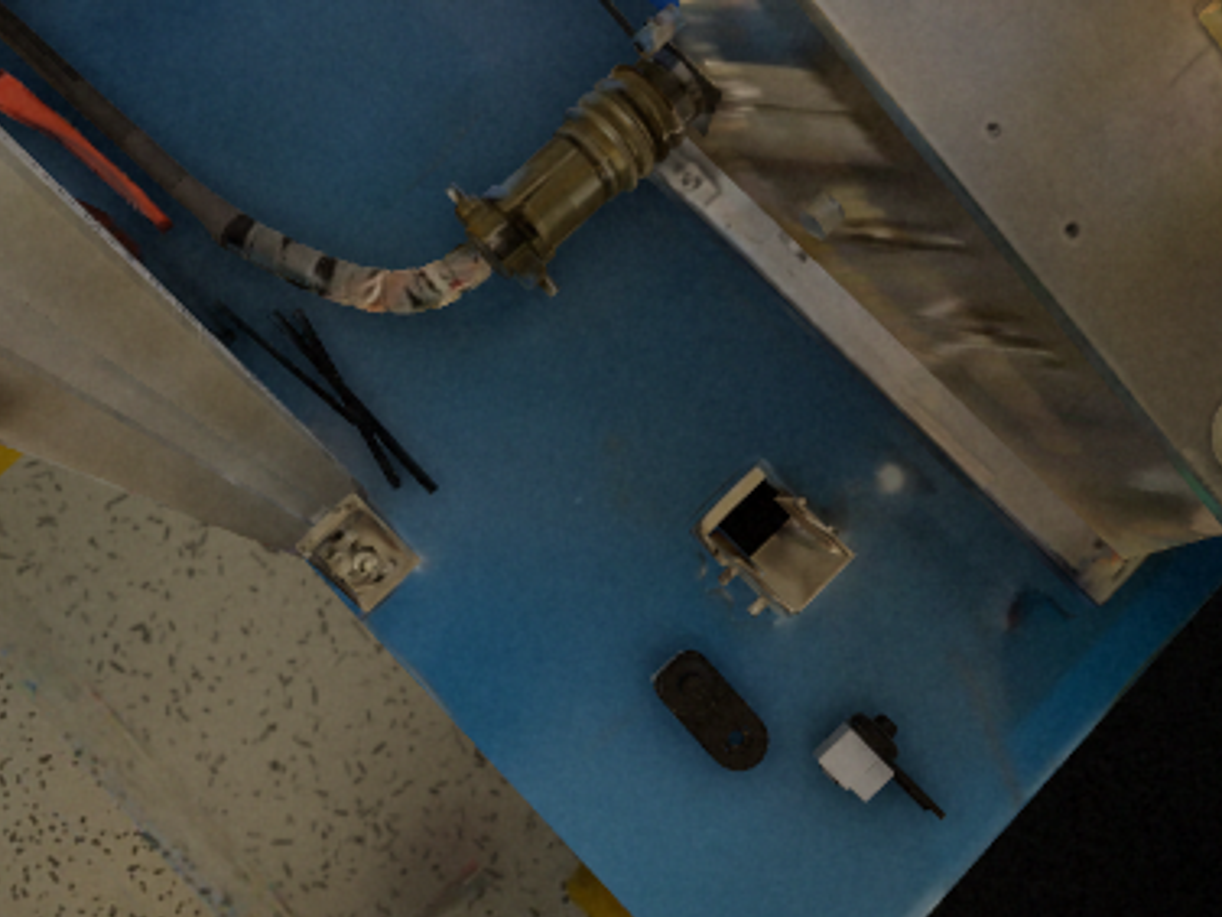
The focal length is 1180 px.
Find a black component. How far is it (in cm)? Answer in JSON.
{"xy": [706, 710], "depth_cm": 47.2}
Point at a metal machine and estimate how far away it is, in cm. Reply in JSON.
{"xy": [989, 346], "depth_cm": 44.2}
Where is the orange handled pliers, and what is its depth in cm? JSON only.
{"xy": [24, 102], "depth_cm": 51.7}
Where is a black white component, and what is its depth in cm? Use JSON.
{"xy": [866, 746], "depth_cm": 47.5}
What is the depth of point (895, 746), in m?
0.475
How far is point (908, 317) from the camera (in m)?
0.476
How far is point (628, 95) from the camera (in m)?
0.454
